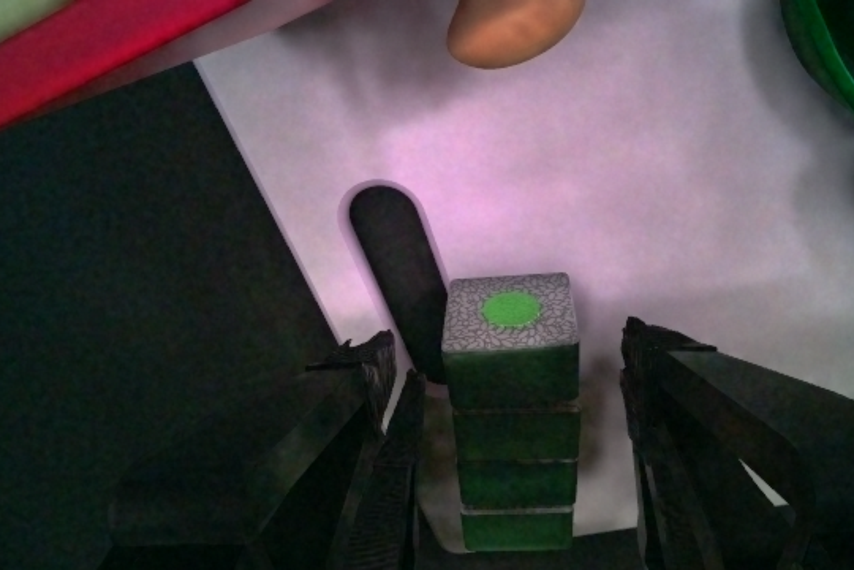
- In 3D, how far are the fingertips from pixel (187, 176) in m?
- 0.107 m in a straight line.
- Distance and direction, both horizontal and vertical, from the gripper's aim to pixel (282, 184) in m?
- Needs 0.065 m to the left and 0.036 m up to point at pixel (282, 184).
- What forward advance puts the fingertips level with pixel (282, 184) in m?
- I'd say 0.024 m.
- whats the distance gripper tips -> pixel (37, 317)
Use m.
- 0.169 m in a straight line.
